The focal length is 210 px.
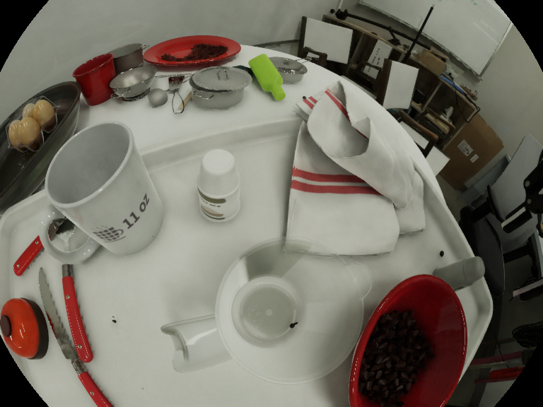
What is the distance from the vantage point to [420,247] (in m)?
0.23

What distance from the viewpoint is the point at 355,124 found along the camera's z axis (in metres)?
0.22

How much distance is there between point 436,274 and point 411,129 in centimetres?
134.1

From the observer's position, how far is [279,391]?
129 mm

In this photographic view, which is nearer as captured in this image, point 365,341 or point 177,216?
point 365,341

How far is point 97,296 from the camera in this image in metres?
0.14

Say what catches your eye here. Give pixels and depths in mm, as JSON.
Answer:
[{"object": "white mug", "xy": [97, 182], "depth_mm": 157}, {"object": "red mug", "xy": [91, 86], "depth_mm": 231}, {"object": "small steel spatula", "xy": [170, 81], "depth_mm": 322}, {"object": "guest chair", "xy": [335, 45], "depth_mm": 1189}, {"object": "red bowl", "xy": [414, 291], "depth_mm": 155}, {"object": "clear measuring jug", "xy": [317, 309], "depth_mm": 148}]

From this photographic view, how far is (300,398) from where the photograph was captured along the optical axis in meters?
0.13

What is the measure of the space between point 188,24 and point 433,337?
3.532ft

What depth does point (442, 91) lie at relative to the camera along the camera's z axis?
1.17m

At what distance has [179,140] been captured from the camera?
218 mm

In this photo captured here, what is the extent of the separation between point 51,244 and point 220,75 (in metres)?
0.33

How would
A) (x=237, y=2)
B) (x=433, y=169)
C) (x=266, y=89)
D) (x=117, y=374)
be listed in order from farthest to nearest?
1. (x=433, y=169)
2. (x=237, y=2)
3. (x=266, y=89)
4. (x=117, y=374)

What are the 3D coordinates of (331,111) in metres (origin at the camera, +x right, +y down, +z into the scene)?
(0.083, -0.127, 0.259)

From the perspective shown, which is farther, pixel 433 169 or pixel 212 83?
pixel 433 169

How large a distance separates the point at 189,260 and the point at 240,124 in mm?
174

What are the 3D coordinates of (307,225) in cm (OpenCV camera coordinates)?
(3.7, 2.3, 21.5)

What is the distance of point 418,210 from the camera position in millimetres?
254
